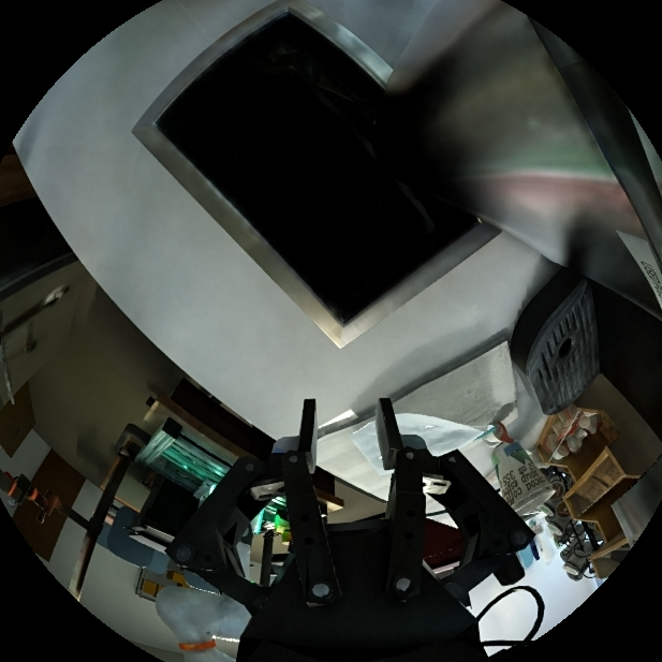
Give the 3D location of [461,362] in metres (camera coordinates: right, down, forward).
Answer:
(0.137, 0.033, 0.243)

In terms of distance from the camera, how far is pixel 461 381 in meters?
0.255

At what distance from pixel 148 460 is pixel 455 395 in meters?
0.713

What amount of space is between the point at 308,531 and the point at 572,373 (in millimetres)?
344

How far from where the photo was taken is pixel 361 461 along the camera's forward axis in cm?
32.4

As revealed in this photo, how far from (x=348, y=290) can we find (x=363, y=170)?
24.5cm

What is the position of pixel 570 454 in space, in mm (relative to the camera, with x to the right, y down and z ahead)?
(464, 240, 298)

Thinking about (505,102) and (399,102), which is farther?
(399,102)

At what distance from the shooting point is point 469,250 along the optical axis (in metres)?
0.189

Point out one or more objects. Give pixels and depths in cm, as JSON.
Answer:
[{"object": "drip tray", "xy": [531, 312], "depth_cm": 20.3}]

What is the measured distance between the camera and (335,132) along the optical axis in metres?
0.367

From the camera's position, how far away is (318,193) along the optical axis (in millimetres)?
429

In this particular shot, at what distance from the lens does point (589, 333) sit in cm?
18.9

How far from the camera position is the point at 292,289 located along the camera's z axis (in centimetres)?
20.6

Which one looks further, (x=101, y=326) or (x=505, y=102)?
(x=101, y=326)

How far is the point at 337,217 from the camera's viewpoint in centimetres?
45.2

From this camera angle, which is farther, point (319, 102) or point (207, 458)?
point (207, 458)

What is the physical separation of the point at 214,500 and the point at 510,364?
0.308 meters
